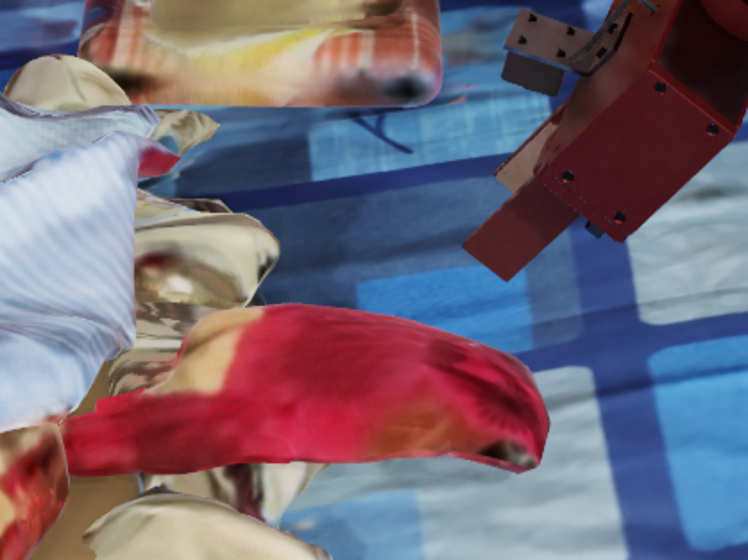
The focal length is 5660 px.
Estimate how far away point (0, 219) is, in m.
2.570
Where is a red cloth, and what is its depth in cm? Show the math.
Pixel: (296, 376)
Endpoints: (134, 391), (538, 387)
Size in pixels = √((538 − 134)² + (391 − 387)²) = 404 px
True size ≈ 18.1 cm
Depth = focal length × true size ÷ size in pixels = 5660 × 18.1 ÷ 404 = 253.6 cm
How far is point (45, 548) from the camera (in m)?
2.505
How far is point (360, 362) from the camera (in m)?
2.517
